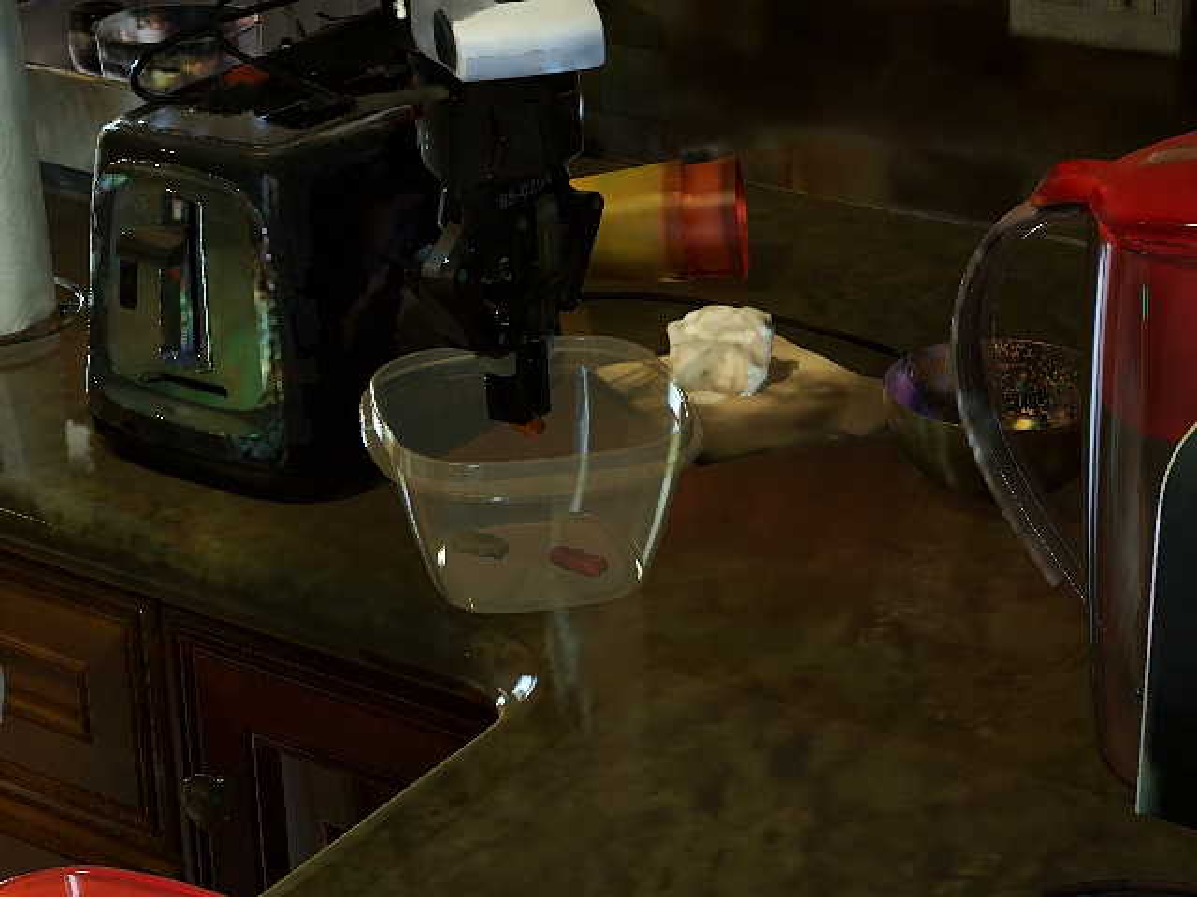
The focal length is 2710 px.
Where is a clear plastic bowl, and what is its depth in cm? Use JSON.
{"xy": [545, 546], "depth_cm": 125.3}
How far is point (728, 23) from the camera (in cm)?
182.2
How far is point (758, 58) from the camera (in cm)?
181.9
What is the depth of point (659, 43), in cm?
185.8
